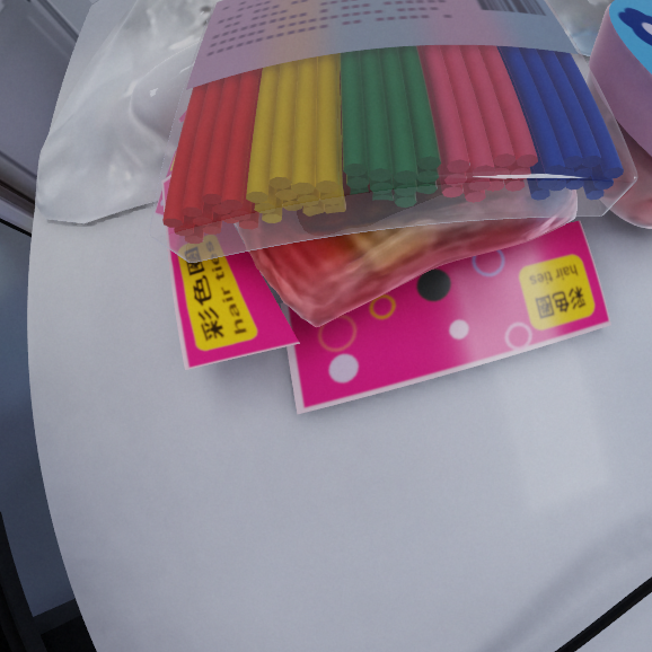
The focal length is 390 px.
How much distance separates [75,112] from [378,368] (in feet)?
0.725

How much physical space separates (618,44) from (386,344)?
4.31 inches

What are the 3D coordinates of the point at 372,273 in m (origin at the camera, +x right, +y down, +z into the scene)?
(0.010, -0.012, 0.086)

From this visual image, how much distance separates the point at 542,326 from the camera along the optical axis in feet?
0.350

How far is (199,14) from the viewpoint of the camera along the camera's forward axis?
0.157 meters

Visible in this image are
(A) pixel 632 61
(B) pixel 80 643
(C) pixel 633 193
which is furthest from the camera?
(B) pixel 80 643

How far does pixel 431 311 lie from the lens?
0.373 ft

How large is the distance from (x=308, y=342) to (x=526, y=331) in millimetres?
67

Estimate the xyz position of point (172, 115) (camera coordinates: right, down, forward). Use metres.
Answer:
(-0.054, -0.076, 0.117)

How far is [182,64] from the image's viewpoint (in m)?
0.111

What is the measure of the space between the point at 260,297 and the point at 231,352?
0.015 meters

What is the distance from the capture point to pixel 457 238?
87 millimetres

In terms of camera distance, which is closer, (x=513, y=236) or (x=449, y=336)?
(x=513, y=236)

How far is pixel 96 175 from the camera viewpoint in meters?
0.159

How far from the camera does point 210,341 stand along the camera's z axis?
0.263ft

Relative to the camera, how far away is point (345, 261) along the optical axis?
0.257ft

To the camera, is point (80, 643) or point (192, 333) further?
point (80, 643)
